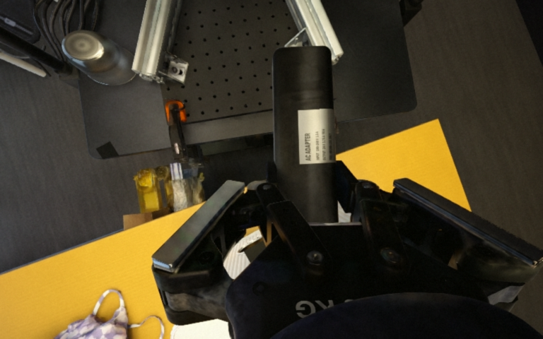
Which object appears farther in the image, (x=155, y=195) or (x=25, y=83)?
(x=25, y=83)

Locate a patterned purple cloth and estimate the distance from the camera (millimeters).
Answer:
(119, 325), 372 millimeters

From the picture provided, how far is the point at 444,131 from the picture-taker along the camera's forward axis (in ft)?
3.980

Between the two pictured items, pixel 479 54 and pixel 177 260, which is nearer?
pixel 177 260

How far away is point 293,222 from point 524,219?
5.862 ft

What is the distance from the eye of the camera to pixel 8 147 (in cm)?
107.8

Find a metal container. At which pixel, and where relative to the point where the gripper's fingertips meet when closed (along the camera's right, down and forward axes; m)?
[76,44], offset (-0.317, -0.189, 0.166)

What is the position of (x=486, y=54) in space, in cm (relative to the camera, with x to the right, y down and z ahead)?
(117.8, -63.3, 124.0)

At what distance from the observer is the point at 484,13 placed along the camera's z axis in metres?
1.246

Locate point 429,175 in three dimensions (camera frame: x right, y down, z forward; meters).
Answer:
(0.302, 0.011, 0.432)

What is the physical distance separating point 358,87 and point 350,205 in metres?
0.354

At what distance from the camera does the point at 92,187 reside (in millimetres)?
1096

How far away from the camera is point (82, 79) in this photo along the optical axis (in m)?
0.398

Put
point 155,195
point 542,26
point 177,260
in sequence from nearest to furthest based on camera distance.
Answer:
1. point 177,260
2. point 155,195
3. point 542,26

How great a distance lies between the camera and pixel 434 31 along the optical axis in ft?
4.021

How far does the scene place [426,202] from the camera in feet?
0.357

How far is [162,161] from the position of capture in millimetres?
1120

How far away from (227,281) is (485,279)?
0.092 m

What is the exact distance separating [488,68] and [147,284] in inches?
70.82
